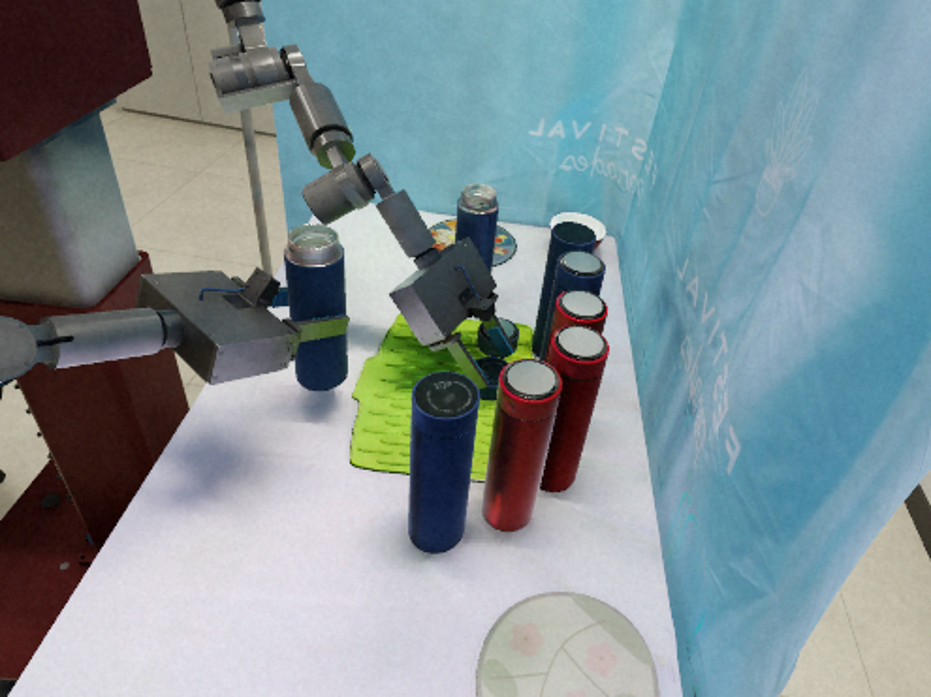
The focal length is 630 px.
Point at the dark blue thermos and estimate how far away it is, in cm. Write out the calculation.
Pixel: (328, 295)
Edge pixels: (311, 223), (319, 317)
Apparent size = √((319 - 311)² + (317 - 223)²) = 94 px
Physical size ≈ 10.6 cm
Distance = focal length · physical size / apparent size = 630 · 10.6 / 94 = 71.0 cm
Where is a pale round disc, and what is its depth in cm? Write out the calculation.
Pixel: (548, 692)
Edge pixels: (475, 691), (658, 691)
Apparent size = 658 - 475 = 183 px
Physical size ≈ 17.7 cm
Distance = focal length · physical size / apparent size = 630 · 17.7 / 183 = 60.9 cm
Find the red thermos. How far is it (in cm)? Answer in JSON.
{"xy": [531, 438], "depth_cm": 63.7}
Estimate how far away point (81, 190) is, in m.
0.71
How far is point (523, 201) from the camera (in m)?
1.27
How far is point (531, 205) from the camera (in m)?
1.28
